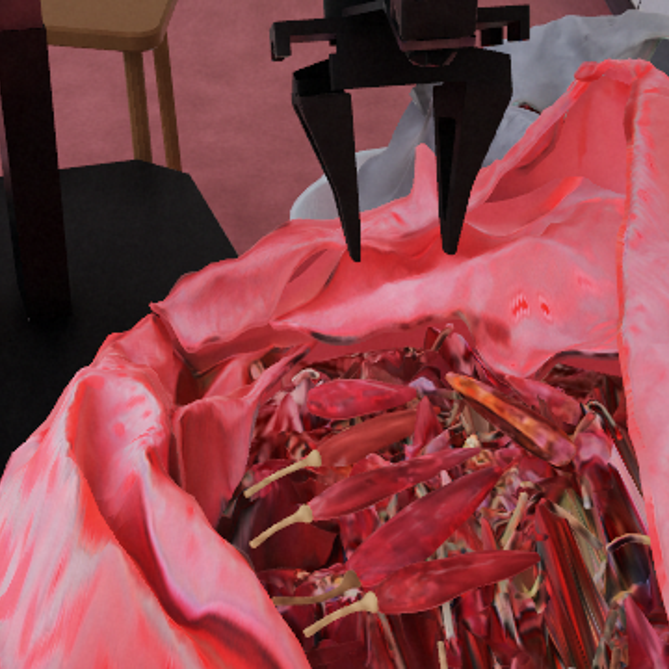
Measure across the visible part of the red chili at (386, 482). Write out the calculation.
Physical size ~ 9.9 cm
Edge pixels: (310, 508), (479, 452)
Apparent size = sqrt((479 - 310)**2 + (508 - 452)**2) = 178 px
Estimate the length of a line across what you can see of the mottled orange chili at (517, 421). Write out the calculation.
Physical size ~ 9.1 cm
Edge pixels: (446, 374), (573, 458)
Apparent size = sqrt((573 - 446)**2 + (458 - 374)**2) = 152 px
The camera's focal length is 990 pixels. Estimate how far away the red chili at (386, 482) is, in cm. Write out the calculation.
Distance from the camera = focal length * physical size / apparent size = 990 * 9.9 / 178 = 55.1 cm
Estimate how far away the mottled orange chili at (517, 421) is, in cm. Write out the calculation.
Distance from the camera = focal length * physical size / apparent size = 990 * 9.1 / 152 = 59.3 cm
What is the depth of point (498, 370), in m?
0.62
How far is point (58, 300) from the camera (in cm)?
115.2
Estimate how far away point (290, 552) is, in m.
0.56
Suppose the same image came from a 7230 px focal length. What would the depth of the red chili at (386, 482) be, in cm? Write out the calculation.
Distance from the camera = focal length * physical size / apparent size = 7230 * 9.9 / 178 = 402.1 cm
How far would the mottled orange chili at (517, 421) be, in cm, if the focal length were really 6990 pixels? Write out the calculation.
Distance from the camera = focal length * physical size / apparent size = 6990 * 9.1 / 152 = 418.5 cm
